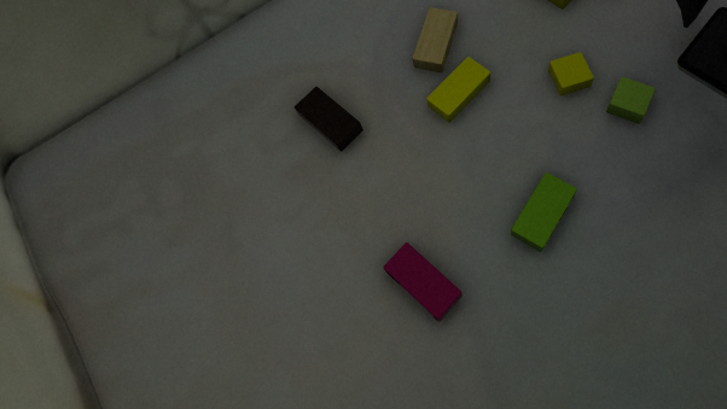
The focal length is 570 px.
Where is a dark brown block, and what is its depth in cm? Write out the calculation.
Location: (320, 112)
Opposite edges: (304, 96), (353, 139)
Span in pixels = √((353 − 304)² + (139 − 96)²) = 65 px
True span ≈ 5.9 cm
Depth = focal length × true span ÷ span in pixels = 570 × 5.9 ÷ 65 = 51.7 cm
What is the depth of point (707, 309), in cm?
39.8
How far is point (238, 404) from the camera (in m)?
0.414
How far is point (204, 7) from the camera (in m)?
0.530
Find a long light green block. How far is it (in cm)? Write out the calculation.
Location: (539, 214)
Opposite edges: (524, 243), (561, 179)
Span in pixels = √((561 − 524)² + (243 − 179)²) = 74 px
True span ≈ 5.7 cm
Depth = focal length × true span ÷ span in pixels = 570 × 5.7 ÷ 74 = 43.9 cm
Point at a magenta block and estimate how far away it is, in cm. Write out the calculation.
Location: (442, 291)
Opposite edges: (393, 255), (451, 308)
Span in pixels = √((451 − 393)² + (308 − 255)²) = 79 px
True span ≈ 5.7 cm
Depth = focal length × true span ÷ span in pixels = 570 × 5.7 ÷ 79 = 41.1 cm
